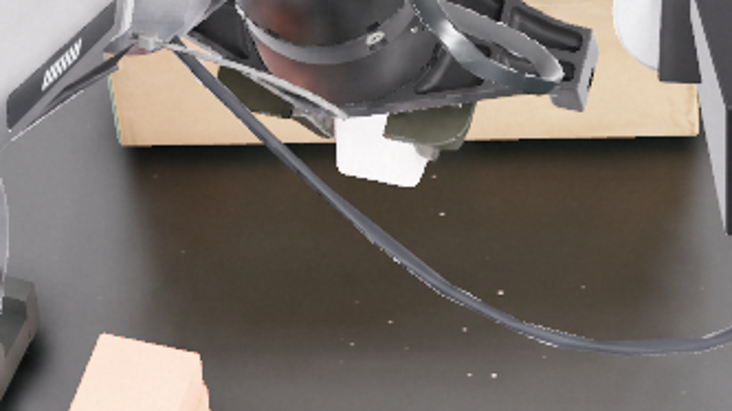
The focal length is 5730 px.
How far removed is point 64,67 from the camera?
143.5cm

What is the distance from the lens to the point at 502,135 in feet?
6.285

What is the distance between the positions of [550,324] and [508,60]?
0.211 metres

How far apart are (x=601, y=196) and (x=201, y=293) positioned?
13.7 cm

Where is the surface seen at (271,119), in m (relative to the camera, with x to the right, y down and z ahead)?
(-0.031, -0.029, 1.910)

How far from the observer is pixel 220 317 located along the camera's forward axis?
1883 mm

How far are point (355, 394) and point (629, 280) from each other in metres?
0.100

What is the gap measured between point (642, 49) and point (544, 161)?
28.98 inches

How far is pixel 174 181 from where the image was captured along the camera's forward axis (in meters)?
1.920

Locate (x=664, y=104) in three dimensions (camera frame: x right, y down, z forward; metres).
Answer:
(0.099, -0.034, 1.902)

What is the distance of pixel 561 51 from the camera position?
1.675 m

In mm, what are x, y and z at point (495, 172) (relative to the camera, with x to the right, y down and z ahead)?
(43, -11, 1916)

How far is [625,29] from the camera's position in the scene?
3.878 ft

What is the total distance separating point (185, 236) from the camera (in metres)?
1.905

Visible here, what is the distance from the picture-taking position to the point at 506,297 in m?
1.882

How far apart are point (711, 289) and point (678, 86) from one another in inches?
2.71

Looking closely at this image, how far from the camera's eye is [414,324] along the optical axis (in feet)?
6.160
